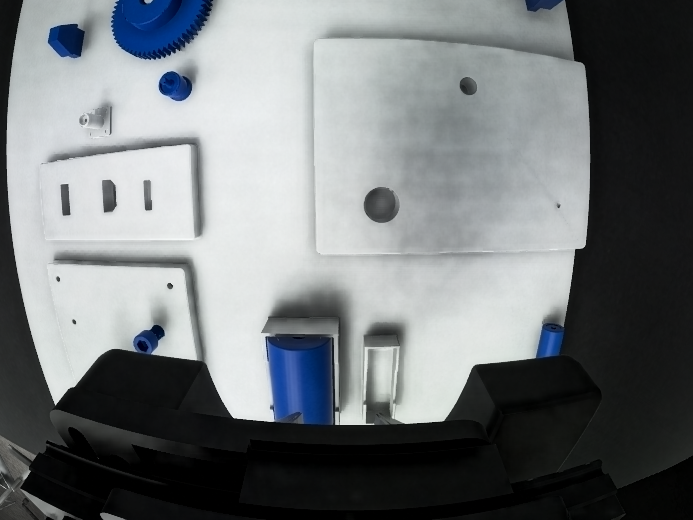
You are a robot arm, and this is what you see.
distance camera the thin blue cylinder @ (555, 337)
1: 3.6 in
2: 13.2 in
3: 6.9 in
3
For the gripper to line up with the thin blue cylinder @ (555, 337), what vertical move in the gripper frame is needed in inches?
0.4 in up
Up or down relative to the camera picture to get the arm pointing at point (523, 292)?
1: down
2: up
2
